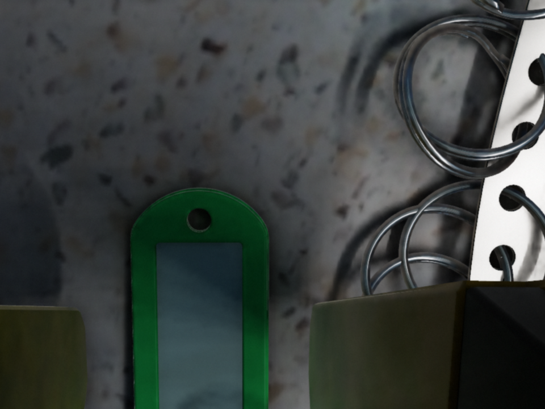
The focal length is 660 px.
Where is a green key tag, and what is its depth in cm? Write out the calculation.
Position in the image: (180, 336)
Edges: (131, 298), (269, 298)
Apparent size = 269 − 131 = 138 px
True size ≈ 2.2 cm
Distance = focal length × true size ÷ apparent size = 660 × 2.2 ÷ 138 = 10.5 cm
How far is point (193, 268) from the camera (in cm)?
10.4
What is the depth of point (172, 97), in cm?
10.2
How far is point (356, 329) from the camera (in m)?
0.060
